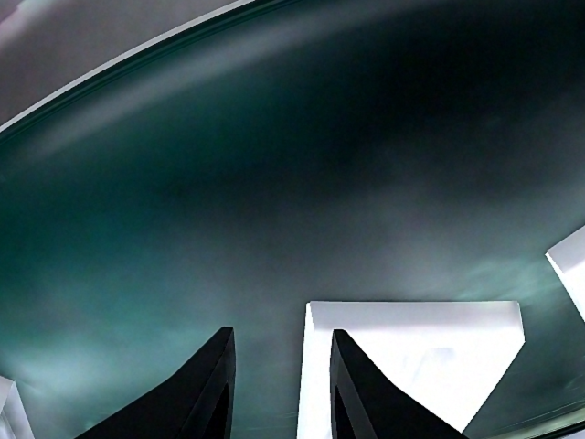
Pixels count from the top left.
Between the spot at pixel (330, 372) and the spot at pixel (466, 390), how much farther out is the latter? Roughly is fine. Spell it out.
eight centimetres
Straight-line distance, the spot at pixel (431, 361) to the spot at pixel (379, 307)? Roughly is fine. Spell it out.
five centimetres
Where along the depth axis is the spot at pixel (431, 361), counting from the camera? Roughly is fine. Spell it out.
twenty centimetres
What's the depth to the spot at pixel (379, 307)? Roughly is fine. Spell it out.
eighteen centimetres
Could you check if the spot at pixel (224, 372) is closer to the camera than 20 centimetres?
yes
What distance is there between the spot at pixel (362, 425) and the spot at pixel (466, 390)? Roughly is fine. Spell it out.
fifteen centimetres
Please estimate how far the spot at pixel (330, 372) lies from the spot at pixel (385, 403). Roughly is fine. Spell it out.
five centimetres
How far is the spot at pixel (362, 425) from where the picture was taken? Roughly is fine. Spell it out.
seven centimetres
